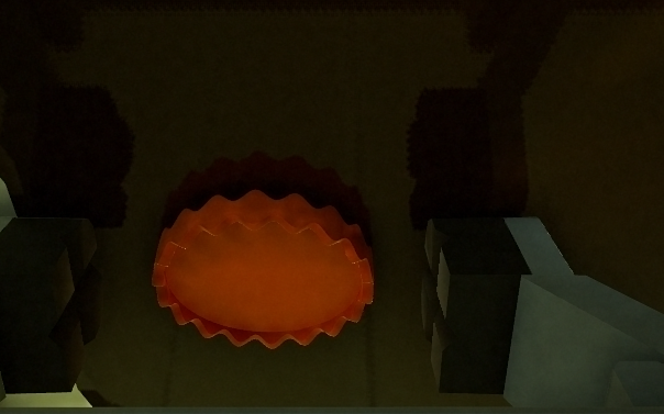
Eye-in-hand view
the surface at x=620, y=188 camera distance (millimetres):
99
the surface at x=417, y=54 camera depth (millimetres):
81
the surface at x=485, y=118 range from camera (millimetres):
89
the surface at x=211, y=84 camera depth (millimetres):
84
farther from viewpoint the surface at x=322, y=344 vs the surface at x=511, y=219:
surface at x=322, y=344
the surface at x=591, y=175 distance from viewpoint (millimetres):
97
